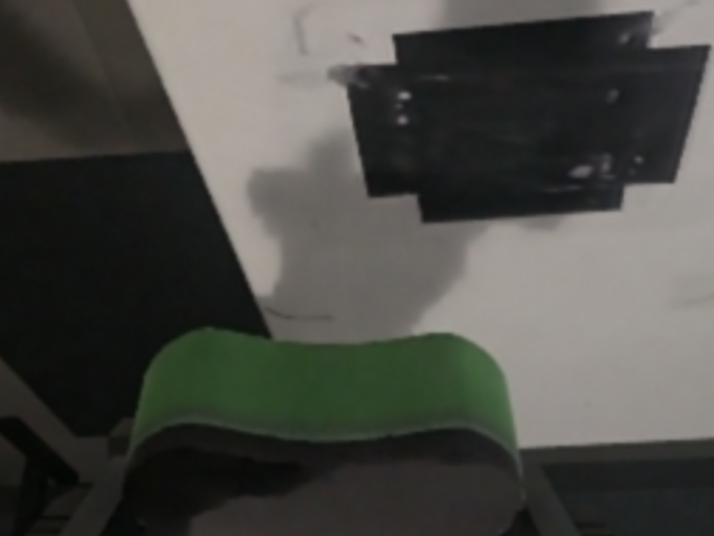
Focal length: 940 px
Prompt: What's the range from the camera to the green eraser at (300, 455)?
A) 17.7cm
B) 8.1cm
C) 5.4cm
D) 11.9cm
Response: D

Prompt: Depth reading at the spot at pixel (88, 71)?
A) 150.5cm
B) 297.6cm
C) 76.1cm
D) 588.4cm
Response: A

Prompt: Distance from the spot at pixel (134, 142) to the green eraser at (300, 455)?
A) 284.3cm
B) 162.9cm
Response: B

